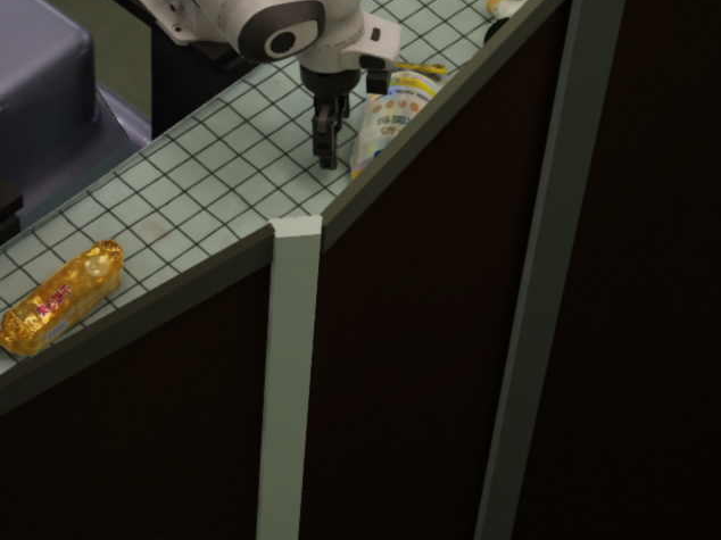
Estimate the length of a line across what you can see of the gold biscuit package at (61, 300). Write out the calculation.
Actual size ≈ 18.5 cm
Opposite edges: (4, 347), (122, 251)
Apparent size = √((122 − 4)² + (347 − 251)²) = 152 px
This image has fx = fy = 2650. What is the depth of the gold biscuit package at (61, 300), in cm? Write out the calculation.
Distance = focal length × actual size ÷ apparent size = 2650 × 18.5 ÷ 152 = 322.5 cm
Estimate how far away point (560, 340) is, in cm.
257.6
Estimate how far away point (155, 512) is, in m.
2.035
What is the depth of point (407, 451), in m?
2.385
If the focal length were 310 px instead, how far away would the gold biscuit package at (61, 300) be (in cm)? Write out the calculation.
Distance = focal length × actual size ÷ apparent size = 310 × 18.5 ÷ 152 = 37.7 cm
